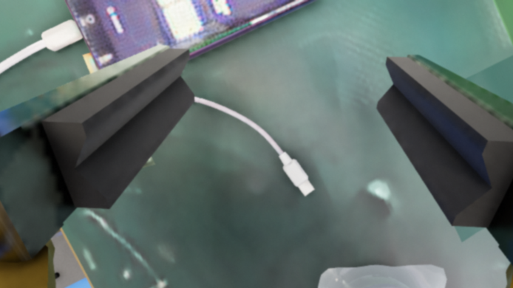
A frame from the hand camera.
Where does the spot at pixel (164, 190) sit, left or right, with respect to the gripper? -> left
How far ahead of your fingertips is the white charging lead plug seen at (294, 174), counting only the way the gripper faces? -> 0.8 inches
Distance and direction, both horizontal and vertical, from the gripper's aim to the white charging cable seen at (245, 118)? -> 0.9 inches left and 1.4 inches down
Is the white charging cable seen at (245, 118) beyond where the jaws end up after a 3.6 inches advance along their pointing direction? Write 1 for yes and 0 for no. -> 0
How far left or right should I steer the arm to line up with the spot at pixel (126, 197)? -> 3.7 inches left
How far does the arm still need to advance before the fingertips are even with the spot at pixel (324, 192)? -> 0.9 inches
In which direction and by how much should the end effector translate sideways to align with the white charging lead plug seen at (294, 174)? -> 0.2 inches right
